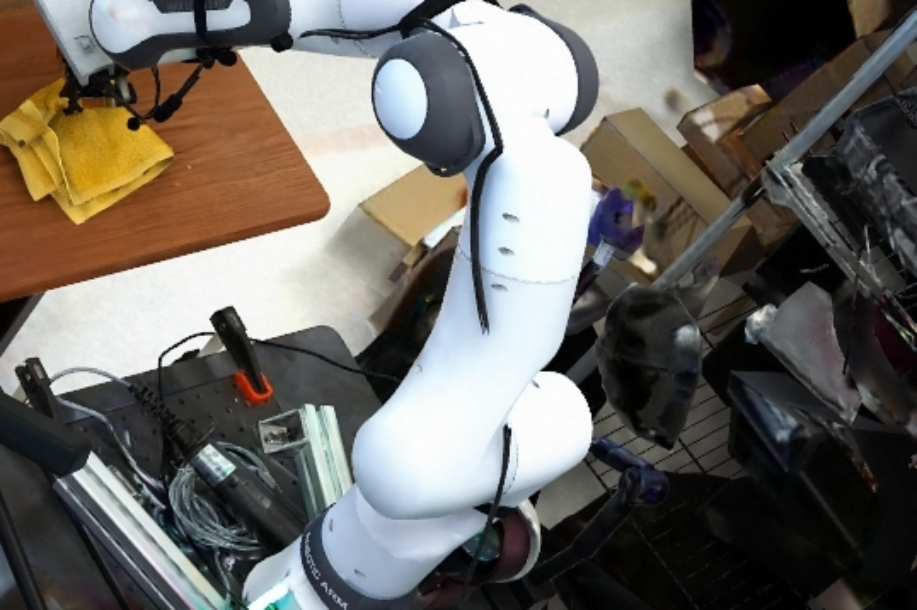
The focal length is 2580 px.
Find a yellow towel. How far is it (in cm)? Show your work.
Pixel: (92, 157)
Endpoints: (45, 87), (119, 199)
Size in pixels = sqrt((119 - 45)^2 + (199 - 87)^2) = 134 px
Physical size ≈ 14.4 cm
Distance from the camera = focal length * physical size / size in pixels = 2580 * 14.4 / 134 = 277.3 cm
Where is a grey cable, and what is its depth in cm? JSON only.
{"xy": [196, 525], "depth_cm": 259.8}
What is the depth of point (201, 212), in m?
2.84
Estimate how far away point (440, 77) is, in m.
2.16
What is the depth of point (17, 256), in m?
2.68
